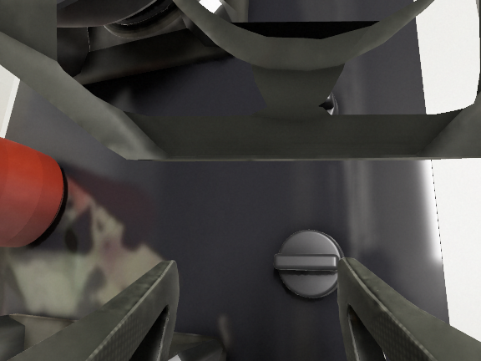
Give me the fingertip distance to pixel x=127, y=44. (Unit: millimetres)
305
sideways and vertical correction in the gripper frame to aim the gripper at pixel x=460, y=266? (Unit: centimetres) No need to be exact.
right: 13, then down: 6
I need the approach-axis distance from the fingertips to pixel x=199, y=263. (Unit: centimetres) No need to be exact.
12
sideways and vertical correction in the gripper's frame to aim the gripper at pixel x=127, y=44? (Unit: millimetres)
left: 129, then up: 51
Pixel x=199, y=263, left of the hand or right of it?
left
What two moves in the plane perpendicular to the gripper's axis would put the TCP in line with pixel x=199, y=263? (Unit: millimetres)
left: 45, then down: 98
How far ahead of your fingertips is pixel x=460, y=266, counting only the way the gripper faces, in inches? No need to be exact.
3
